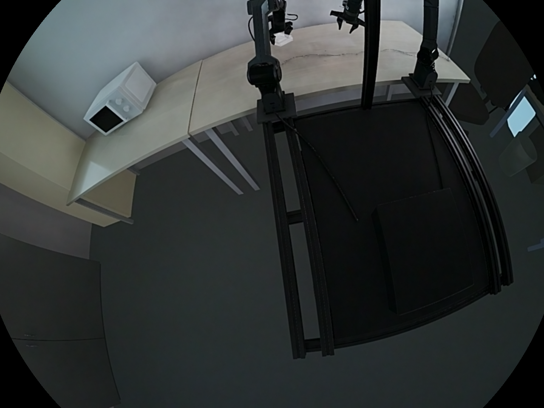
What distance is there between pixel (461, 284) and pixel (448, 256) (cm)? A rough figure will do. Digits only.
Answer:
8
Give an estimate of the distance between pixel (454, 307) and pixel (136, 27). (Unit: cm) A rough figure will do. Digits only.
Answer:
188
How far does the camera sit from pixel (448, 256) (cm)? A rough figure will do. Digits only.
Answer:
33
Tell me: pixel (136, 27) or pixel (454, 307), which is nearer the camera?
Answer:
pixel (454, 307)
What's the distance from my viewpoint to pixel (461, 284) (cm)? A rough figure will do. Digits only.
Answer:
30
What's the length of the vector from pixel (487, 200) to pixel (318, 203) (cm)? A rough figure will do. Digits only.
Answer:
58
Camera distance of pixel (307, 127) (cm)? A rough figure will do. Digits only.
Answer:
63
